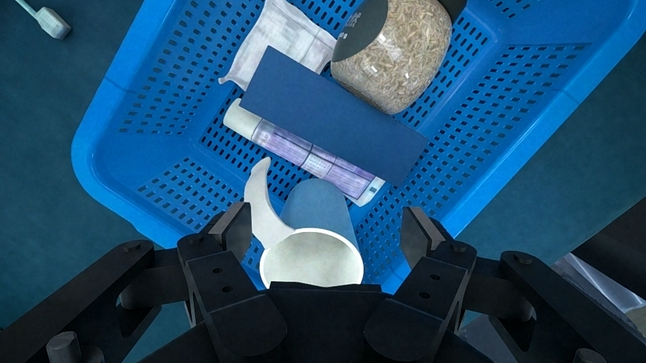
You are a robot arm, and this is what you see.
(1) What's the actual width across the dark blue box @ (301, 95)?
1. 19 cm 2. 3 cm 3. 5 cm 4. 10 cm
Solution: 3. 5 cm
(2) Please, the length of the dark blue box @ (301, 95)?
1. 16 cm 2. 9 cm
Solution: 1. 16 cm
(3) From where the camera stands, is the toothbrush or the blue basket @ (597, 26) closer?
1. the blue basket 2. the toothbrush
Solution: 1. the blue basket
